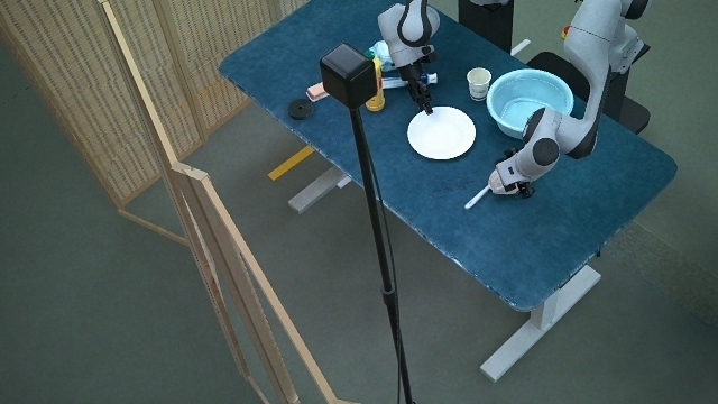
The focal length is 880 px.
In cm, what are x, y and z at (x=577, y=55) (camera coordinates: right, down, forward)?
(55.2, -37.0, 222.2)

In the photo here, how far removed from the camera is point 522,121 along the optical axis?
2.736 metres

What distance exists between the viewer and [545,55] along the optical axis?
12.263 ft

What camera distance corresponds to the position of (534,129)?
226.9 cm

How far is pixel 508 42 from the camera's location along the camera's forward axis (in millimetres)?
3276

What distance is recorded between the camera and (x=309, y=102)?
9.366 ft

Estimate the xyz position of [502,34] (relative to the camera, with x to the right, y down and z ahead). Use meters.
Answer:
(0.522, -0.612, 3.207)

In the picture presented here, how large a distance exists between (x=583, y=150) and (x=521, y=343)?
102.3 cm

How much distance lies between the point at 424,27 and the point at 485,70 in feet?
1.079

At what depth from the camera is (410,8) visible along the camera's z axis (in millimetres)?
2533

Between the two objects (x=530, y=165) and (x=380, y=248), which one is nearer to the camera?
(x=380, y=248)

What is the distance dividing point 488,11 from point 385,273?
154.7cm

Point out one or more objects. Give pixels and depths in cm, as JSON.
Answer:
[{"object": "white round plate", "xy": [439, 139], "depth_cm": 272.5}, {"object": "paper cup", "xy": [476, 77], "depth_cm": 280.6}, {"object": "dark round disc", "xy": [295, 110], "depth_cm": 284.0}]

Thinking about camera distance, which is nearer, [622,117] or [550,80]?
[550,80]

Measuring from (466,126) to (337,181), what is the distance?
38.06 inches

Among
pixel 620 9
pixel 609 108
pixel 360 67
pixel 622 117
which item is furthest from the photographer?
pixel 622 117

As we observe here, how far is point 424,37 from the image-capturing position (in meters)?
2.548

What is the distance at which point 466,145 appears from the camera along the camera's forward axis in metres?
2.685
